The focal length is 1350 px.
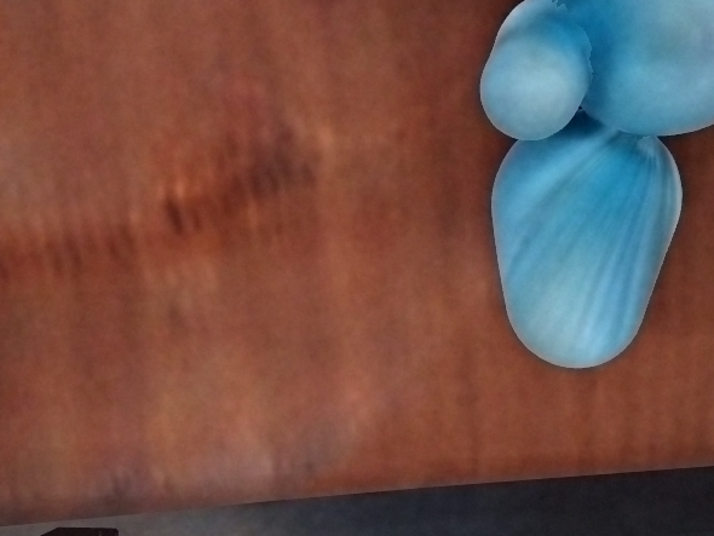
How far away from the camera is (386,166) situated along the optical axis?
19.7 centimetres

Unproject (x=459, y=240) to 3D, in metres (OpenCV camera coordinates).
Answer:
(0.015, -0.004, 0.202)

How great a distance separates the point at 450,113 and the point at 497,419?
51 mm

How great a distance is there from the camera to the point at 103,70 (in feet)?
0.62

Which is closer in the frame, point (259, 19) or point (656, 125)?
point (656, 125)

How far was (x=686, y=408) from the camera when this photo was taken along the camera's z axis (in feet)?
0.70

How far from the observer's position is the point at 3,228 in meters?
0.20

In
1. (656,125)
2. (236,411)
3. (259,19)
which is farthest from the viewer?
(236,411)

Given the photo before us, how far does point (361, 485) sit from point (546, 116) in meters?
0.08

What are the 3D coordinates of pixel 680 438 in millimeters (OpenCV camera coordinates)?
(52, 27, 216)

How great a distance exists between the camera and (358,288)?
20.4 cm

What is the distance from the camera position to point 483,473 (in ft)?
0.72

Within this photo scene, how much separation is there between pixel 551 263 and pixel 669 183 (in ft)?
0.06

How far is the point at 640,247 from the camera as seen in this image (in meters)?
0.17

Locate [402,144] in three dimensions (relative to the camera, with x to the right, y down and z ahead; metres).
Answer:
(0.007, -0.018, 0.195)

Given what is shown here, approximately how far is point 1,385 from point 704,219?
0.11 meters

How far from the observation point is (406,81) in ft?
0.63

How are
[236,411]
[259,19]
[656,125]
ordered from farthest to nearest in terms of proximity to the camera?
1. [236,411]
2. [259,19]
3. [656,125]

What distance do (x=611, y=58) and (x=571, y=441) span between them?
2.97 inches

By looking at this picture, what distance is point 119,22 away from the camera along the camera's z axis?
18.7 cm

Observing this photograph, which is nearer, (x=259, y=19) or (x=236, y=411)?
(x=259, y=19)

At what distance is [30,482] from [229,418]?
34 millimetres
